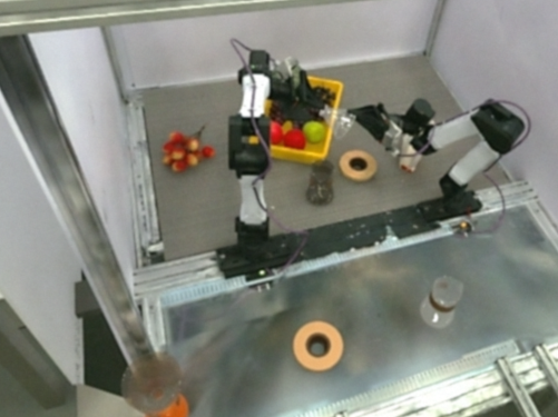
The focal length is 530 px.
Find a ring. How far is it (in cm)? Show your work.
Location: (329, 333)
Edge pixels: (295, 335), (340, 357)
Size in the image = √((340 − 295)² + (357 − 335)²) = 50 px
Physical size ≈ 11.9 cm
Depth = focal length × physical size ÷ size in the image = 530 × 11.9 ÷ 50 = 126.1 cm
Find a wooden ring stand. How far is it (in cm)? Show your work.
Location: (366, 166)
Edge pixels: (339, 165), (376, 165)
Size in the image = 376 − 339 = 37 px
Physical size ≈ 11.7 cm
Depth = focal length × physical size ÷ size in the image = 530 × 11.7 ÷ 37 = 167.6 cm
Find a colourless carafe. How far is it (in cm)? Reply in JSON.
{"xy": [442, 303], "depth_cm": 129.3}
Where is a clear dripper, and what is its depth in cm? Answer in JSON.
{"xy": [334, 118], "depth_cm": 149.1}
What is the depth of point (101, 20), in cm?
54.2
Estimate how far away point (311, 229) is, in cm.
154.1
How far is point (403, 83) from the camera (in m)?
2.042
